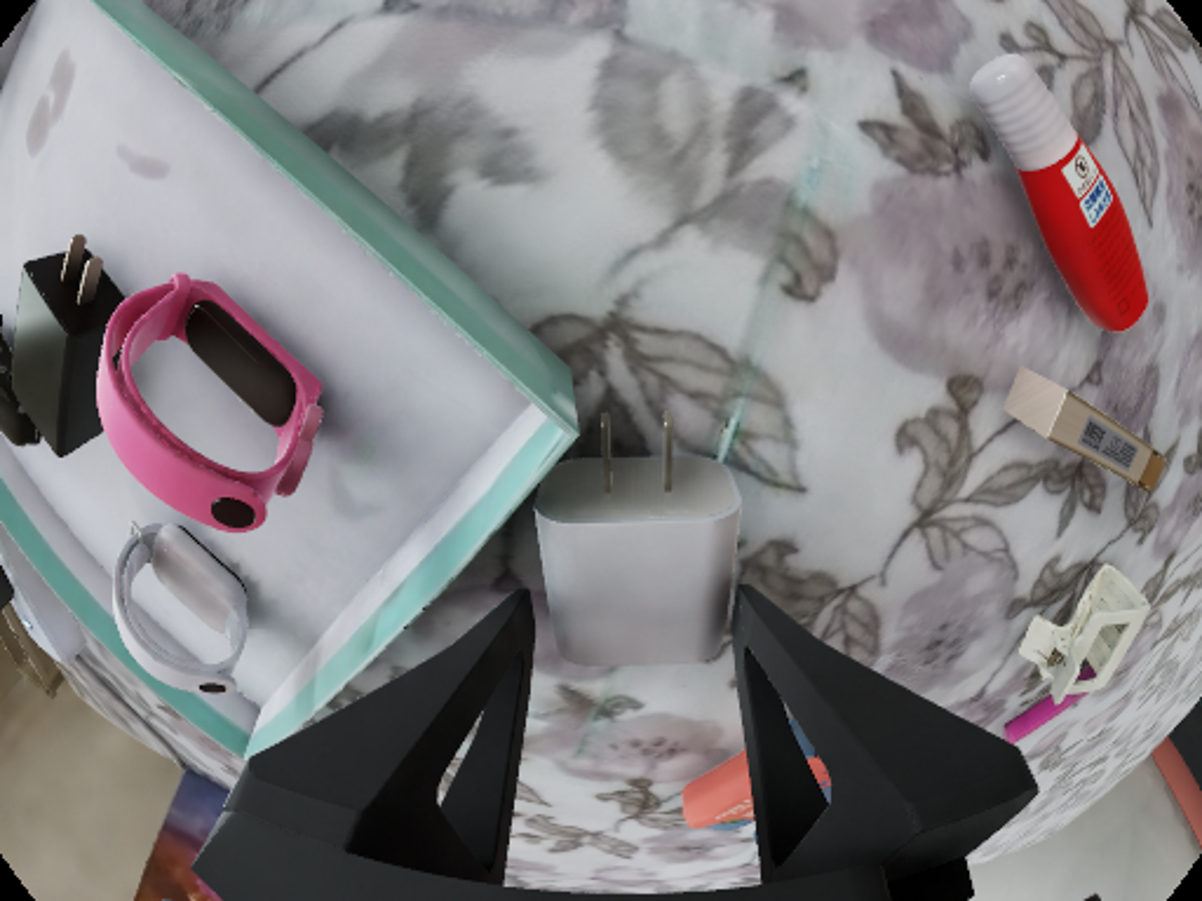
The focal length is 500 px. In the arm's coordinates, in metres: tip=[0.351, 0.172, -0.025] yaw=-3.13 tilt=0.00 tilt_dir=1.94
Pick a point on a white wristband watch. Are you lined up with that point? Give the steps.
White wristband watch: pixel (219, 611)
Spot straight below the gripper: (632, 553)
Error right in the image ≈ -0.147 m
Error up in the image ≈ -0.024 m
Image right, in the arm's axes = (cos(yaw), sin(yaw)) = (cos(-3.13), sin(-3.13)) = (-1.000, -0.012)
Image up, in the arm's axes = (-sin(yaw), cos(yaw)) = (0.012, -1.000)
Move = error right × image right + error up × image up = -0.147 × (-1.000, -0.012) + (-0.024) × (0.012, -1.000) = (0.147, 0.026) m
Target = tip + move = (0.351, 0.172) + (0.147, 0.026) = (0.498, 0.198) m
Length of the move = √(0.147² + 0.026²) = 0.149 m
Lined up (within 0.02 m)? 0.149 ≥ 0.02, so no
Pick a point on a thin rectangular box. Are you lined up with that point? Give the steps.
Thin rectangular box: pixel (1029, 395)
Spot straight below the gripper: (632, 553)
Error right in the image ≈ 0.109 m
Error up in the image ≈ 0.049 m
Image right, in the arm's axes = (cos(yaw), sin(yaw)) = (cos(-3.13), sin(-3.13)) = (-1.000, -0.012)
Image up, in the arm's axes = (-sin(yaw), cos(yaw)) = (0.012, -1.000)
Move = error right × image right + error up × image up = 0.109 × (-1.000, -0.012) + 0.049 × (0.012, -1.000) = (-0.108, -0.050) m
Target = tip + move = (0.351, 0.172) + (-0.108, -0.050) = (0.243, 0.122) m
Length of the move = √((-0.108)² + (-0.050)²) = 0.119 m
Lined up (within 0.02 m)? 0.119 ≥ 0.02, so no
